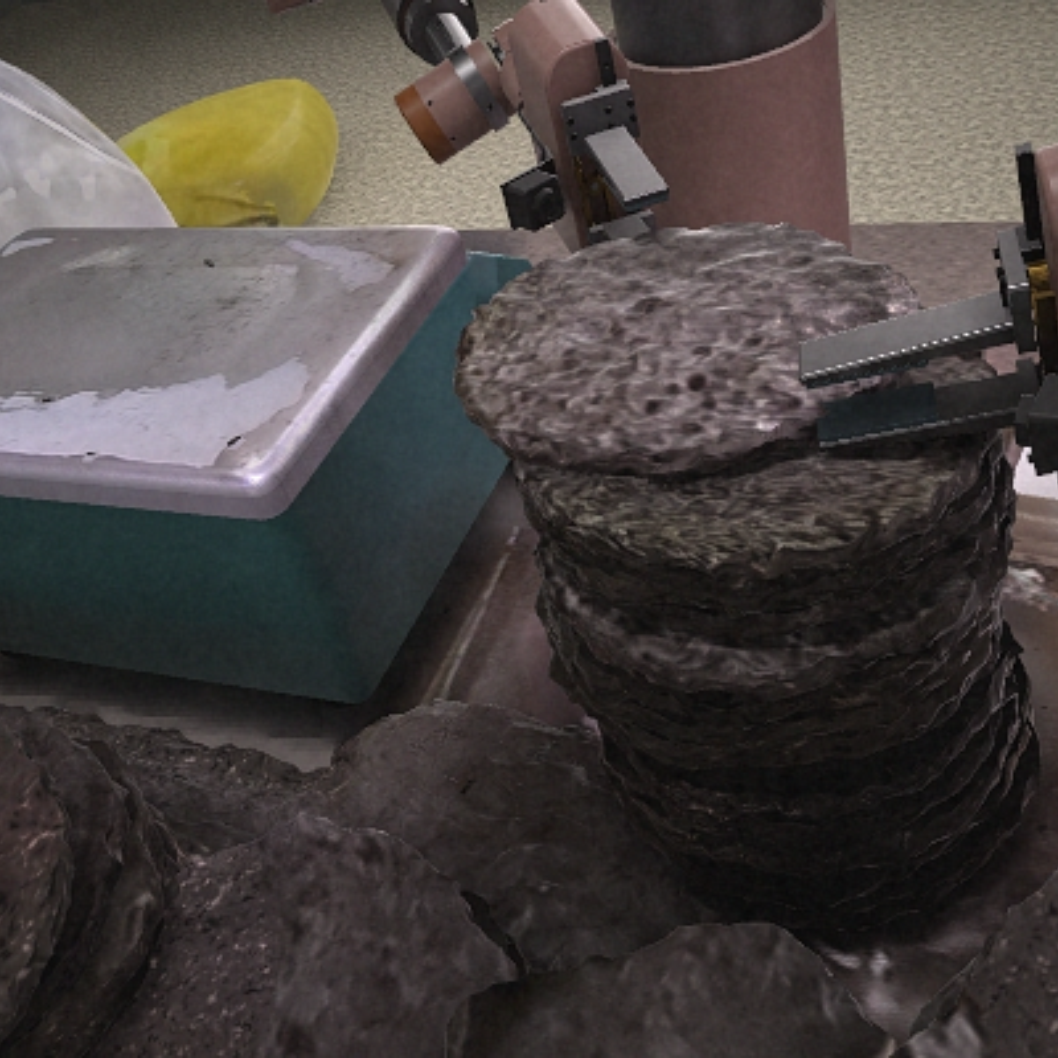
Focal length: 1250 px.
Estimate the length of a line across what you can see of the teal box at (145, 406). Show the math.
Physical size ~ 27.0 cm
Edge pixels: (105, 666), (173, 227)
Size in the image = sqrt((173 - 105)**2 + (666 - 227)**2) = 444 px
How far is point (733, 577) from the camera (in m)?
0.444
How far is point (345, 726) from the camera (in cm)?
70.6
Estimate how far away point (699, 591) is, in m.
0.453
